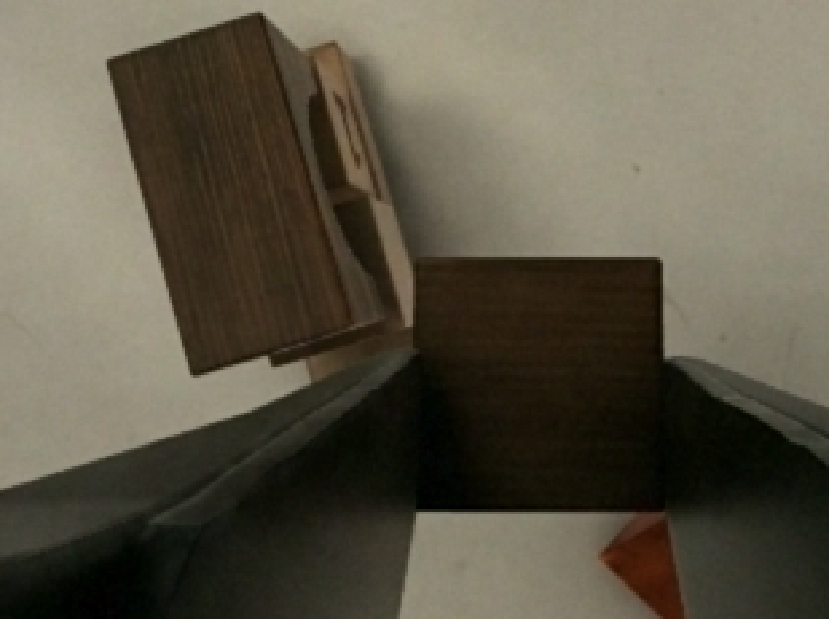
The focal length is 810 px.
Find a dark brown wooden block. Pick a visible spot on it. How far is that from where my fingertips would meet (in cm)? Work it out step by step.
Where the fingertips would meet: at (538, 333), depth: about 9.7 cm
Dark brown wooden block: at (234, 261), depth: about 14.2 cm
Forward = object depth - fingertip depth = 14.2 - 9.7 = 4.5 cm
Right of the fingertips: about -5.3 cm
Down from the fingertips: about -0.5 cm
Straight-line distance = sqrt(forward^2 + right^2 + down^2) = sqrt(4.5^2 + (-5.3)^2 + (-0.5)^2) = 7.0 cm
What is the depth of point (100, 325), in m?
0.22
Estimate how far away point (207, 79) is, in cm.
14.5
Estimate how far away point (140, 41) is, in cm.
22.5
